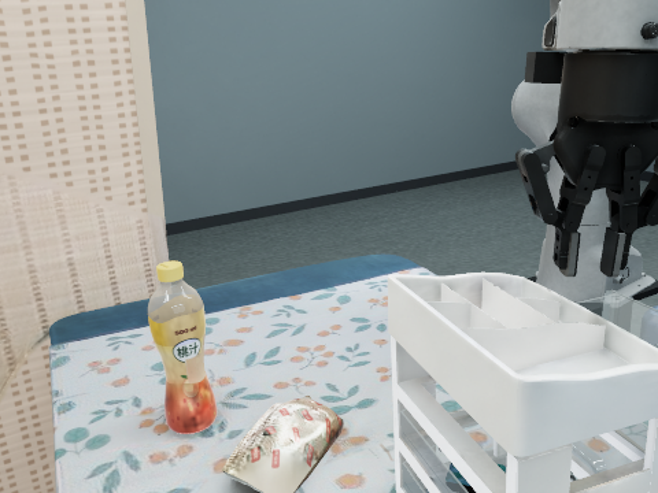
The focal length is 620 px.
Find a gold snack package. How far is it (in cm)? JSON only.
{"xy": [276, 443], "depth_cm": 69.9}
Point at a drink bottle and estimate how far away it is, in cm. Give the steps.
Location: (170, 326)
Edges: (171, 282), (193, 433)
Span in the image = √((193 − 171)² + (433 − 282)²) = 153 px
True span ≈ 19.7 cm
Distance from the camera = focal length × true span ÷ span in the image = 620 × 19.7 ÷ 153 = 79.8 cm
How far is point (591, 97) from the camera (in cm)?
44.4
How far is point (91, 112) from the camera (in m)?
1.146
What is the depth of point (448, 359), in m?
0.485
